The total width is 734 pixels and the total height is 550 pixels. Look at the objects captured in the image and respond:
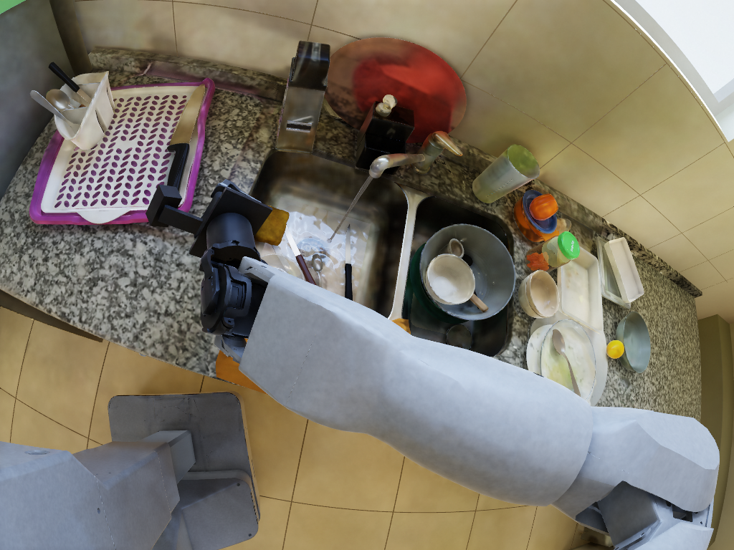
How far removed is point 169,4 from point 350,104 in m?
0.464

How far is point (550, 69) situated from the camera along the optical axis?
492 mm

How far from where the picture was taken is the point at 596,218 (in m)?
0.834

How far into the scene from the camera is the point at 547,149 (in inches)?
26.96

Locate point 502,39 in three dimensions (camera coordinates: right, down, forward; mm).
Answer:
(241, -421, 467)

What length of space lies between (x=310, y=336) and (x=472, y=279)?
525 mm

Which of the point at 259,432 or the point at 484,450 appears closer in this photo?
the point at 484,450

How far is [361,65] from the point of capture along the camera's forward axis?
1.884 feet

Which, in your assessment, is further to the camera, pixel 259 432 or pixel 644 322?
pixel 259 432

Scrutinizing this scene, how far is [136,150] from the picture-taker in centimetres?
53.6

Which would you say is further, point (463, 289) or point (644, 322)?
point (644, 322)

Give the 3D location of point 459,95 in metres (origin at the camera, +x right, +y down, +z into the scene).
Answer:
(0.187, -0.364, 0.602)

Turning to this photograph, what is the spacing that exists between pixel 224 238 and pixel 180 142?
0.368 m

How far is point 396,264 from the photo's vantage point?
680 millimetres

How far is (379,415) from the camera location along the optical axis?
8.73 inches

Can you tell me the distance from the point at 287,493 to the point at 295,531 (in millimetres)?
185

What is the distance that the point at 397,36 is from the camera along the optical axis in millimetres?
514
